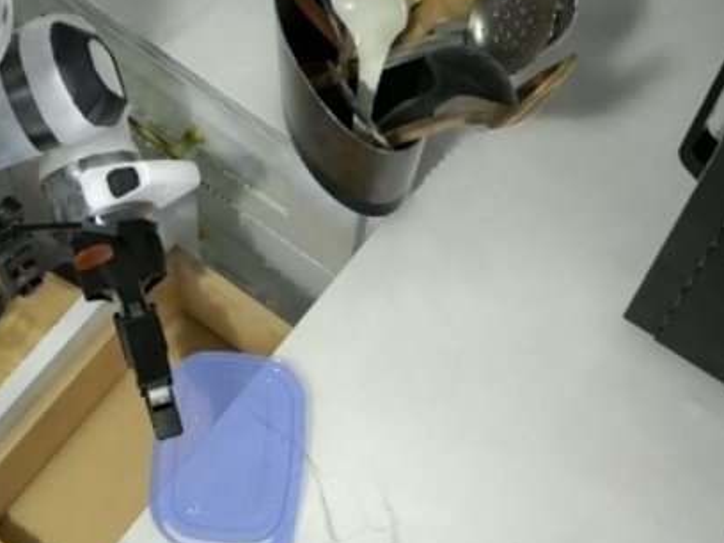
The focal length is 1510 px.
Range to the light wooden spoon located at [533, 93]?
1.01 m.
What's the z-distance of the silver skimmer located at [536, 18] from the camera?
1.10 m.
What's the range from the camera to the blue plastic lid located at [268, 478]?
1.19 m.
